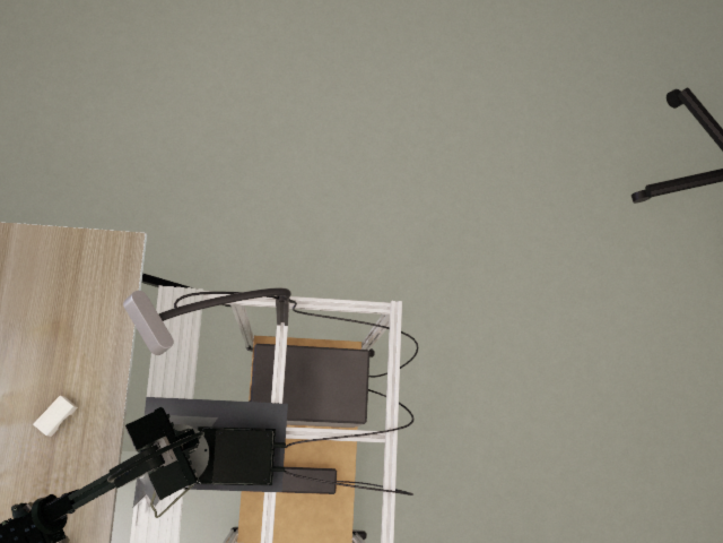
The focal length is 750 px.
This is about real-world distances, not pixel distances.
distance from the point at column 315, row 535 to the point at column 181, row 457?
Roughly 0.98 m in a straight line.
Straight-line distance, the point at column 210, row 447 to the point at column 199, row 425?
Estimated: 0.06 m.
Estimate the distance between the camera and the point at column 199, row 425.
Close to 1.32 m.
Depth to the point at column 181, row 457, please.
I'd estimate 0.94 m.
